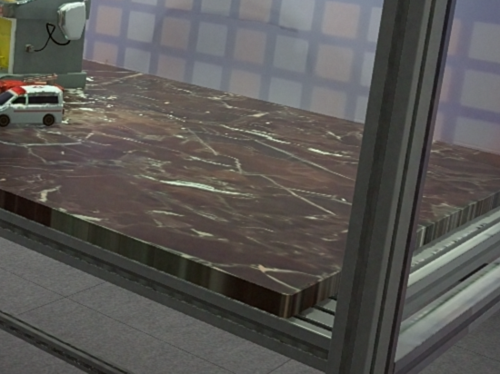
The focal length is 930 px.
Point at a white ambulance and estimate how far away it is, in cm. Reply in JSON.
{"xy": [48, 110], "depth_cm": 120.7}
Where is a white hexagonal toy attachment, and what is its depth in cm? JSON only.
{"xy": [70, 26], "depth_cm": 142.8}
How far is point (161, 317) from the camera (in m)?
2.449
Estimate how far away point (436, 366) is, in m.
2.318
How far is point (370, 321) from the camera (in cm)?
67.5
